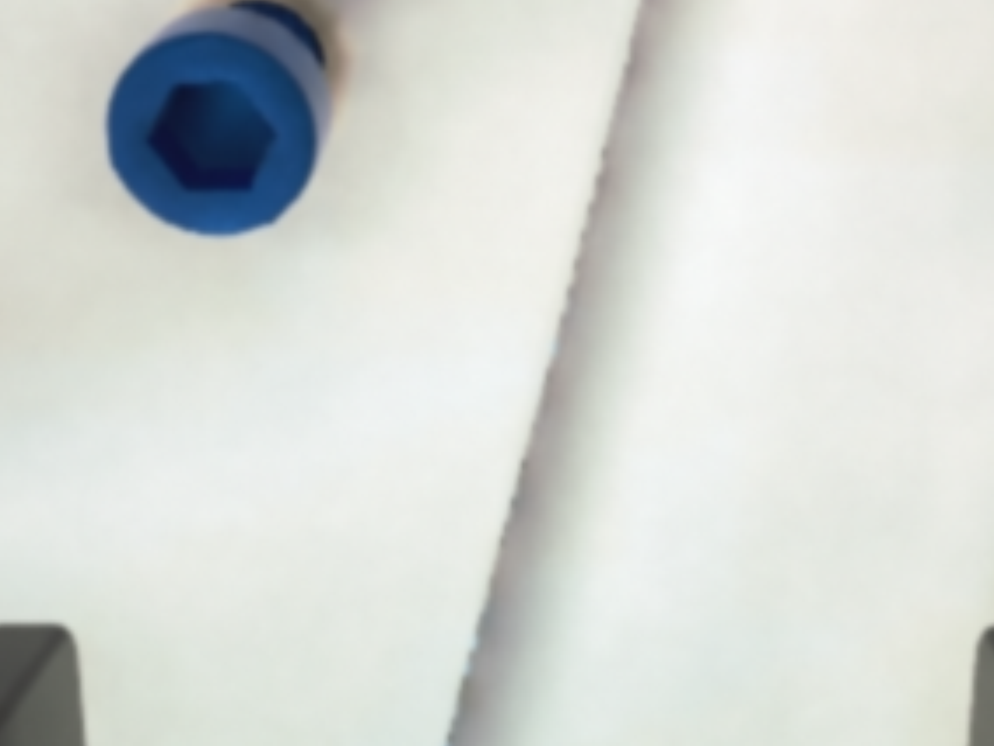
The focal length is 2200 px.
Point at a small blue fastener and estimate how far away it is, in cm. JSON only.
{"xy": [225, 162], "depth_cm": 13.6}
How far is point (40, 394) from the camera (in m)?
0.16
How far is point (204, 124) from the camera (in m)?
0.14
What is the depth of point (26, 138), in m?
0.15
